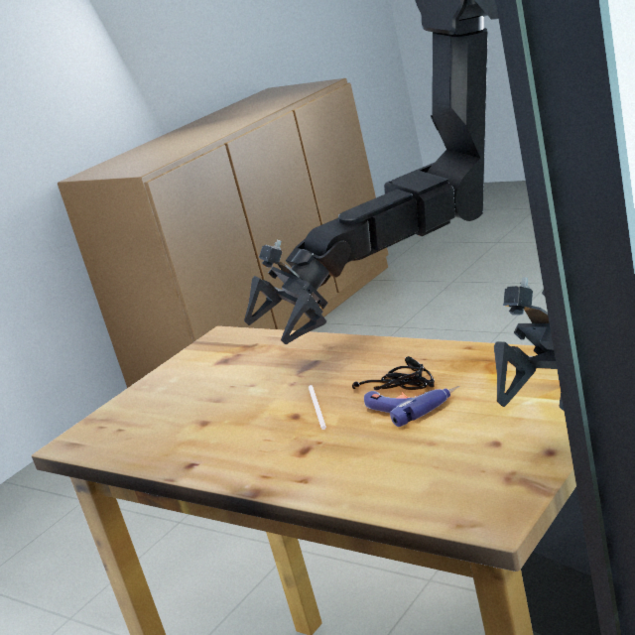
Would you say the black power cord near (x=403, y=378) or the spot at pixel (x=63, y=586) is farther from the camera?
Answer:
the spot at pixel (x=63, y=586)
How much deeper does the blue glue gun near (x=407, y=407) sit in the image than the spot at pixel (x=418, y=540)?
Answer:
~0.8 ft
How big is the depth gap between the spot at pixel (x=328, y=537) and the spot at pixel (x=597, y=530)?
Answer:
~1.3 ft
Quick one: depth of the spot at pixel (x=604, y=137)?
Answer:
~2.7 ft
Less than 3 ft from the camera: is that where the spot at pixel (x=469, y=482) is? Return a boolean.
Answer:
false
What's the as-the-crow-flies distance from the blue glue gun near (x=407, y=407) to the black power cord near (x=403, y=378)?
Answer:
~0.3 ft
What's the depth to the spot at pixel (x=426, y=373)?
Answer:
~5.2 ft
